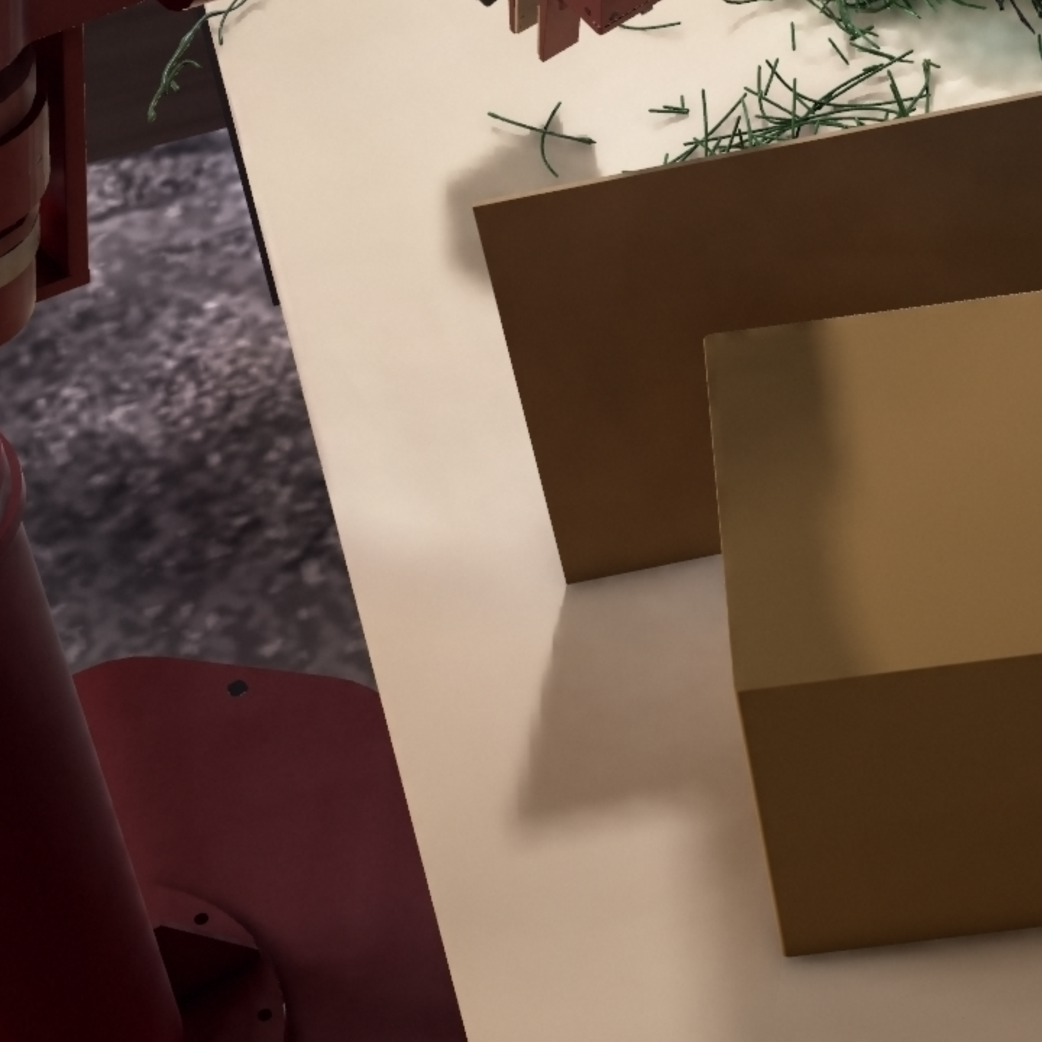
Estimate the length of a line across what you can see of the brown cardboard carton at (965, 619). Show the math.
Physical span ≈ 26.8 cm
Edge pixels: (927, 305), (1003, 931)
Span in pixels = √((1003 - 927)² + (931 - 305)²) = 631 px
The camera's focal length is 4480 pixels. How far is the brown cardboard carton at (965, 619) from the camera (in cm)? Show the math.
Depth = focal length × physical span / span in pixels = 4480 × 26.8 / 631 = 190.3 cm
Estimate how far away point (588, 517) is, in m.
2.074
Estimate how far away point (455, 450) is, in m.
2.170
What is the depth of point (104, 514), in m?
3.309
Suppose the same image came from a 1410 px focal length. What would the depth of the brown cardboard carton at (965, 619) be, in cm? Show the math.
Depth = focal length × physical span / span in pixels = 1410 × 26.8 / 631 = 59.9 cm
